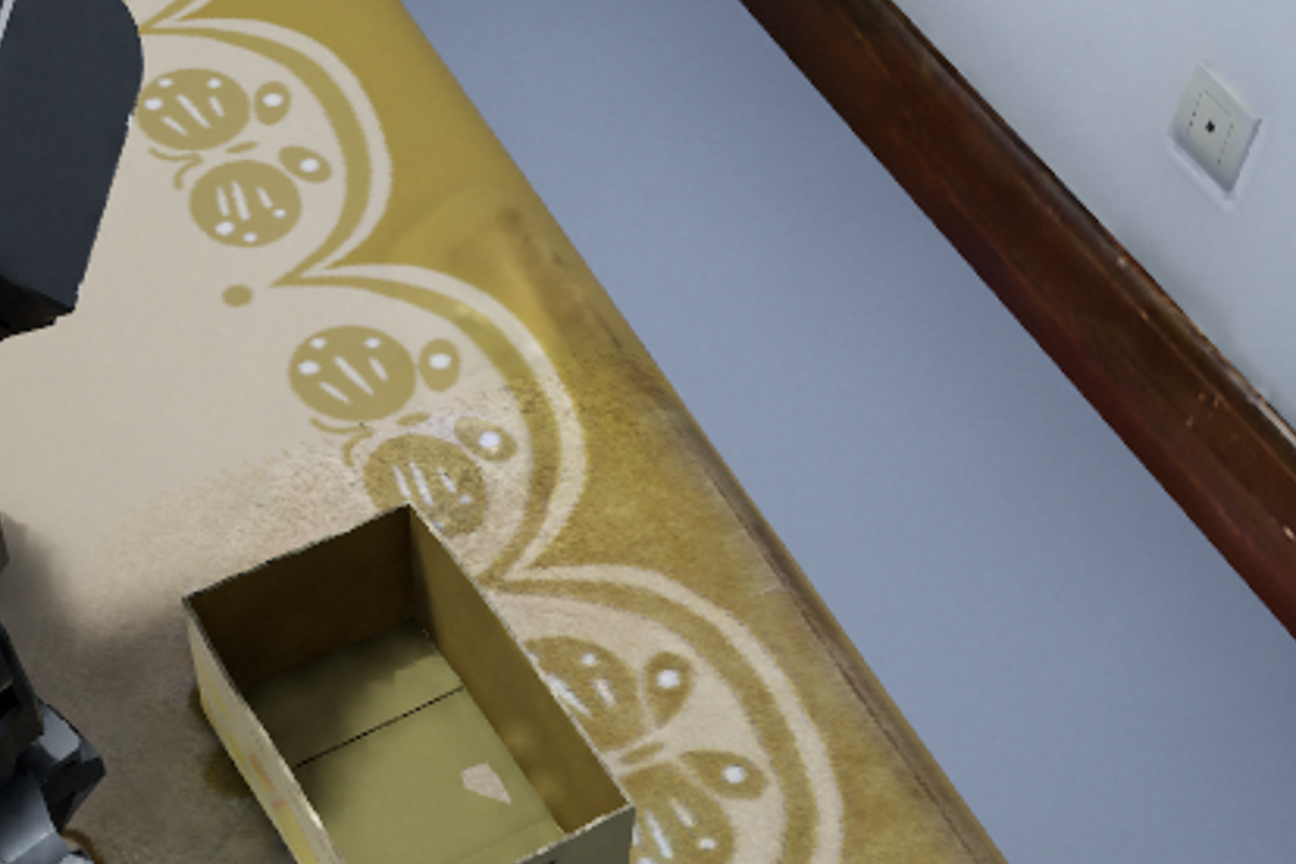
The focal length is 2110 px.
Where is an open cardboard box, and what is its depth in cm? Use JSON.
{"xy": [339, 690], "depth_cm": 125.8}
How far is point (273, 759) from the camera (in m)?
1.107
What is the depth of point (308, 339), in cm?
144.8
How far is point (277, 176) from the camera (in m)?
1.546
